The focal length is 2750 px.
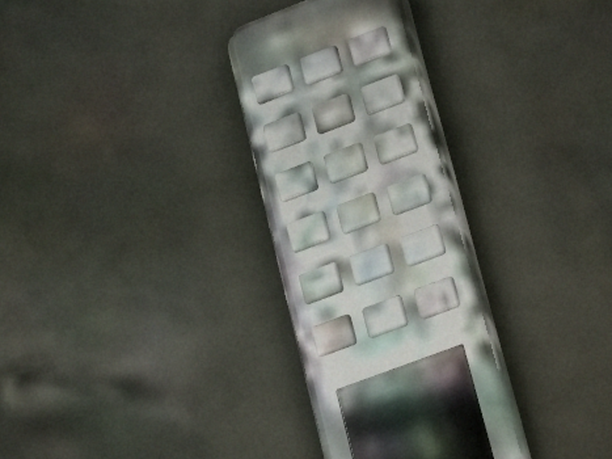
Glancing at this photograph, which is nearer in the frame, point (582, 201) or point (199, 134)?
point (582, 201)

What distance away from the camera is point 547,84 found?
658 mm

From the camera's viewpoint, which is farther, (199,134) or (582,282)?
(199,134)

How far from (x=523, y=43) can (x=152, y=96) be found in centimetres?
9.6

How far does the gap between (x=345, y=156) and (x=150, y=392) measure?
73 millimetres

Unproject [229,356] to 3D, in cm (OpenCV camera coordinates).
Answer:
(-1.8, 3.0, 65.9)

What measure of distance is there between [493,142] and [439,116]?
1.6 cm

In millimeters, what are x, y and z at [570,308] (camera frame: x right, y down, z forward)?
(61, 18, 632)

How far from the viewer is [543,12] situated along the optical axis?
668mm

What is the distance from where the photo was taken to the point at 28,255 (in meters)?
0.680

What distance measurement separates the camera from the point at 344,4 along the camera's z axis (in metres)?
0.676

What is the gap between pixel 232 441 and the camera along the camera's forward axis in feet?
2.119

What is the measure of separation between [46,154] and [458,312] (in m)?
0.121

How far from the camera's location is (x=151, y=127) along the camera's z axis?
2.269 feet

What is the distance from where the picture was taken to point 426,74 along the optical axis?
0.670m

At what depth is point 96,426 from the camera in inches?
25.59

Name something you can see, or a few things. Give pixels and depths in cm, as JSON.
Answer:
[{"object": "white remote", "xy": [409, 335], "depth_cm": 63.5}]
